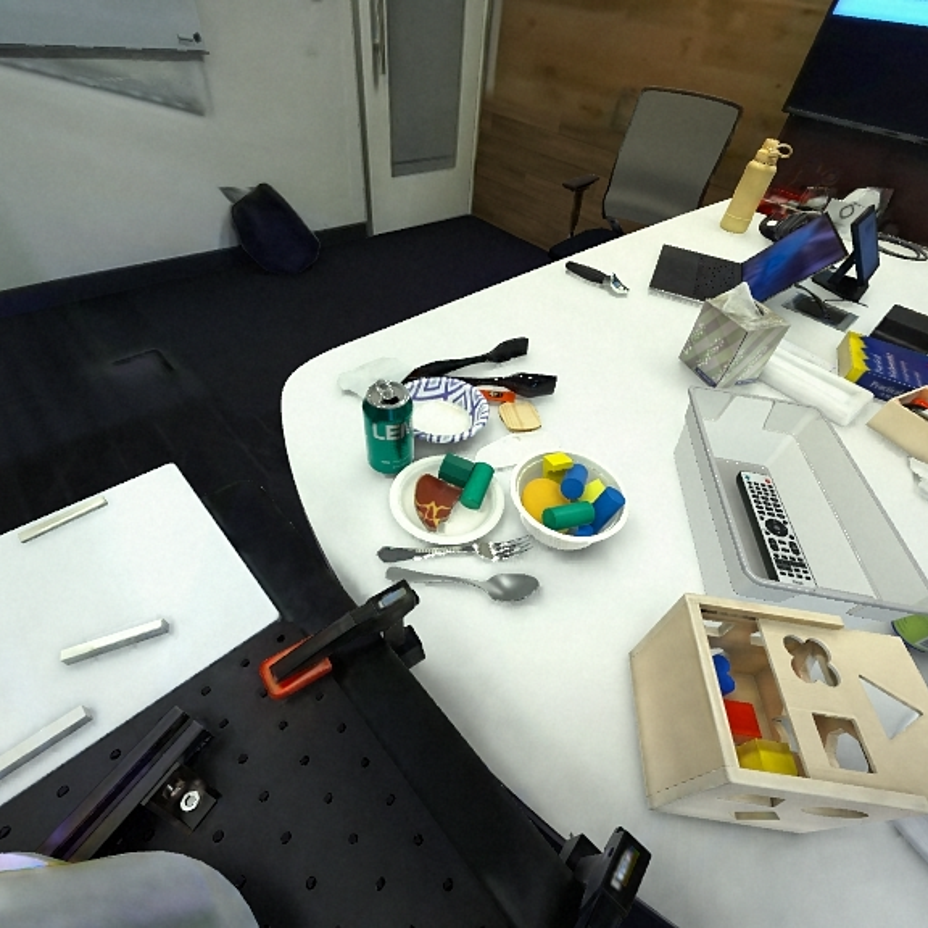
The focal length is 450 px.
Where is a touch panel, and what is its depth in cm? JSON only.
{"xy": [865, 224], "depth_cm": 119.9}
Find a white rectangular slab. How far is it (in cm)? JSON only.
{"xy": [152, 575], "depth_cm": 33.9}
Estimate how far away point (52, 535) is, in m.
0.352
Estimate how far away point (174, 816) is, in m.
0.240
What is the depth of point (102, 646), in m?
0.295
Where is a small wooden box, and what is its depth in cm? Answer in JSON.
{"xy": [923, 448], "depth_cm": 78.3}
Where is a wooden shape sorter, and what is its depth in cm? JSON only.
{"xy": [762, 671], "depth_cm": 47.0}
